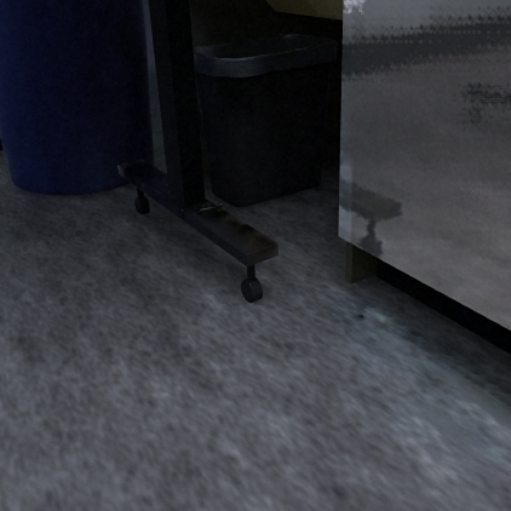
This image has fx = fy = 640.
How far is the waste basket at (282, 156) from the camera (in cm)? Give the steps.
True size ≈ 42.7 cm
Edge pixels: (262, 36), (285, 196)
Size in pixels = √((285 - 262)² + (196 - 36)²) = 162 px
Distance = focal length · true size / size in pixels = 640 · 42.7 / 162 = 168.7 cm
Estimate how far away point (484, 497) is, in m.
0.787
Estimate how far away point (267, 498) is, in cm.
80.3
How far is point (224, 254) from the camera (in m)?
1.404
